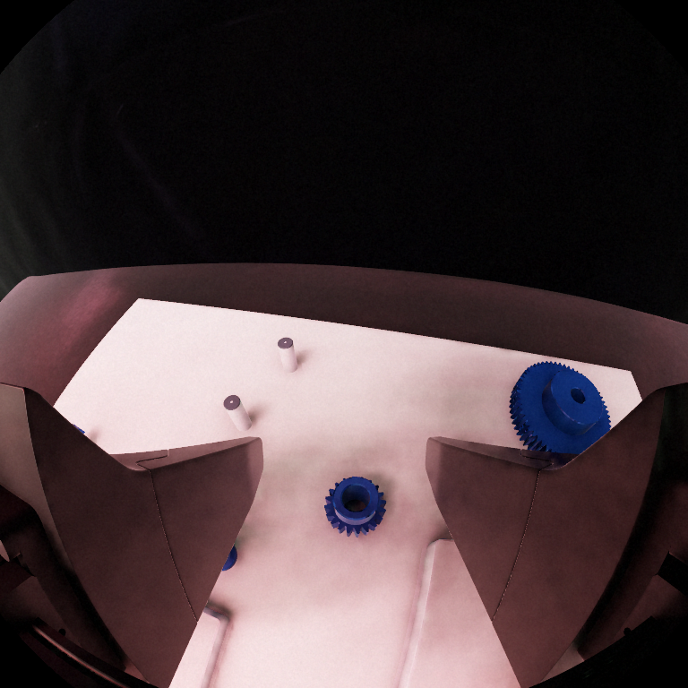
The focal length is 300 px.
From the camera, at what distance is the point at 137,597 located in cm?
2.6

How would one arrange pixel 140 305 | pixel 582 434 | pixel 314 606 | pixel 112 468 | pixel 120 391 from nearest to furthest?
1. pixel 112 468
2. pixel 314 606
3. pixel 582 434
4. pixel 120 391
5. pixel 140 305

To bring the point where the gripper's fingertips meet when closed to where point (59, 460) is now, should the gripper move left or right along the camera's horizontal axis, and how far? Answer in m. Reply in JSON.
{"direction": "left", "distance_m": 0.032}

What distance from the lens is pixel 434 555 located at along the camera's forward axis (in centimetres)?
8.0

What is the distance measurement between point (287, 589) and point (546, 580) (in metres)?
0.09

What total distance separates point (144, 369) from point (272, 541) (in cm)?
12.6

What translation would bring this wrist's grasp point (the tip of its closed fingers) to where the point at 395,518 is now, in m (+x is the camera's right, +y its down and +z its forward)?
(0.020, 0.033, 0.015)

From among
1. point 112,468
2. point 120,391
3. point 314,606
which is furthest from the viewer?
point 120,391

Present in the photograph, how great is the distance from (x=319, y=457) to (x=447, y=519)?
6.8cm

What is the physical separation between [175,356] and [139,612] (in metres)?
0.16

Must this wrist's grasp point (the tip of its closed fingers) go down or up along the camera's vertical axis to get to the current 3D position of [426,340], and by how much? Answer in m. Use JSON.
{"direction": "up", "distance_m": 0.037}

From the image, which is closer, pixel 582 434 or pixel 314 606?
pixel 314 606

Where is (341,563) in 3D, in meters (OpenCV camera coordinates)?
(-0.001, 0.081, 0.090)

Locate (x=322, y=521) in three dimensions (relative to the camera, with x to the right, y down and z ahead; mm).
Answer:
(-8, 68, 102)

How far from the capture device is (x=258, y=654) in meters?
0.06

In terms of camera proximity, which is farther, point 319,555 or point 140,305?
point 140,305

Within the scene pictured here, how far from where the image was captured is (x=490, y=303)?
0.669ft

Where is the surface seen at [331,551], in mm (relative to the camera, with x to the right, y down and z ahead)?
(-4, 77, 94)

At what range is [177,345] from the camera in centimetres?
16.9

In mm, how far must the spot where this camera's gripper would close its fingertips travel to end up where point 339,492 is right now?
15

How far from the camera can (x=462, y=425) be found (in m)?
0.13

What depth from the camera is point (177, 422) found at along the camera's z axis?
0.13 m

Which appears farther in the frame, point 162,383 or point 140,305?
point 140,305

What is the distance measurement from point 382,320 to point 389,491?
0.11 metres

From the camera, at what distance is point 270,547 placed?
3.70 inches

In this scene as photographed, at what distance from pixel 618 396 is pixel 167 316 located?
31.0 cm

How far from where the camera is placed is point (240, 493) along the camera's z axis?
0.07 metres
